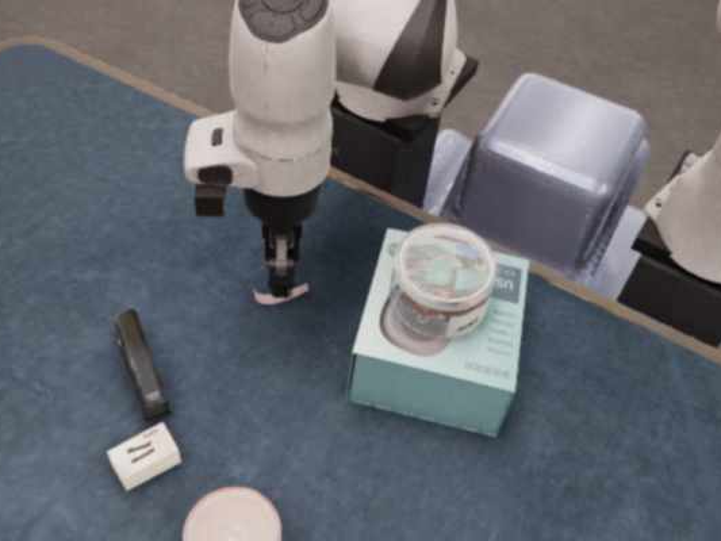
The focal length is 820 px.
What depth would a depth sensor at the camera report for the small white box near x=134, y=453? In cm, please. A rough figure will do.
=> 80 cm.
What depth would a depth sensor at the camera report for the teal box near x=384, y=363? In cm, please. A rough figure will do.
=> 82 cm.
What depth would a depth sensor at the camera report for the clear round jar near x=448, y=326? In cm, please. A rough figure will do.
=> 82 cm.
What depth would a depth sensor at the camera report for the black stapler near x=140, y=379? In cm, please. A rough figure will do.
=> 84 cm.
What depth would a depth sensor at the camera report for point x=660, y=295? In cm, please. A rough figure will do.
=> 108 cm.
What depth would a depth sensor at the camera report for point x=475, y=180? In cm, please. A rough figure will do.
=> 118 cm.
What's farther from the viewpoint: point x=464, y=303 or point x=48, y=153?
=> Point x=48, y=153.
